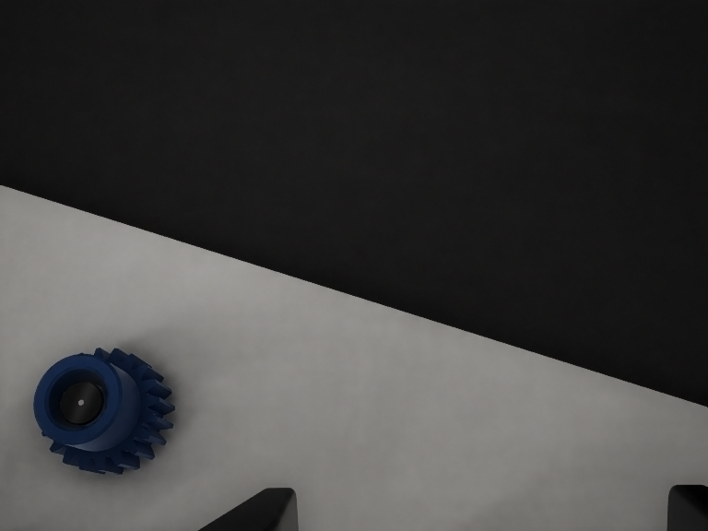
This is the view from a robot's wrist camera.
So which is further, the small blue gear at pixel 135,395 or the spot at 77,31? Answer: The spot at 77,31.
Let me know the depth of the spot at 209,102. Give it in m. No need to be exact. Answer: About 0.18 metres.
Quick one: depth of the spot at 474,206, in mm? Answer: About 170 millimetres.
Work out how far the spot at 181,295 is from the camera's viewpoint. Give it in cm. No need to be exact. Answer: About 16 centimetres.
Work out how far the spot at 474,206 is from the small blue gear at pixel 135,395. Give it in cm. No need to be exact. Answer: About 8 centimetres.
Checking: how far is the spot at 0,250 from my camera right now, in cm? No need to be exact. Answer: About 17 centimetres.
